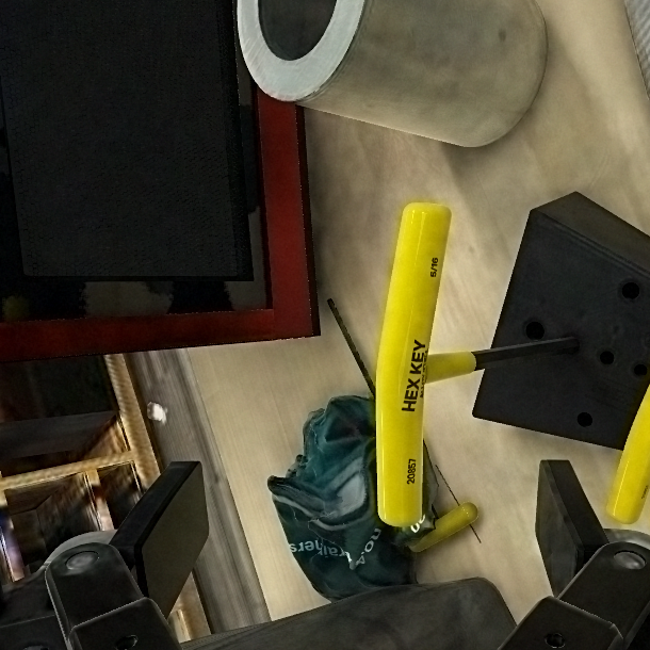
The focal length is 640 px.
the surface at 374,34 vertical offset from gripper line, tool frame - 12.8 cm up
which closer to hand, the surface at 606,308 or the surface at 364,332 - the surface at 606,308
